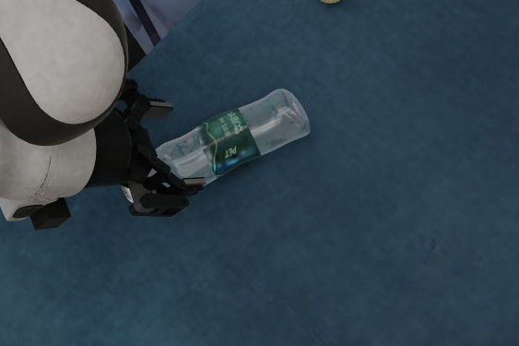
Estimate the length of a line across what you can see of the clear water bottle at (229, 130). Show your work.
True span ≈ 6.2 cm
Endpoints: (221, 113), (244, 162)
Apparent span = √((244 - 221)² + (162 - 113)²) = 54 px
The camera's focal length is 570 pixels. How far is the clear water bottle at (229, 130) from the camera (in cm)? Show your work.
Distance = focal length × true span / apparent span = 570 × 6.2 / 54 = 65.4 cm
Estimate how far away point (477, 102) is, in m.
0.67
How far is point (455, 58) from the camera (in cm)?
67.5
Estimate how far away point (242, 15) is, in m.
0.72
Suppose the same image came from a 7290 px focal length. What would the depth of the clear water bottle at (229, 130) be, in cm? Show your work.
Distance = focal length × true span / apparent span = 7290 × 6.2 / 54 = 837.0 cm
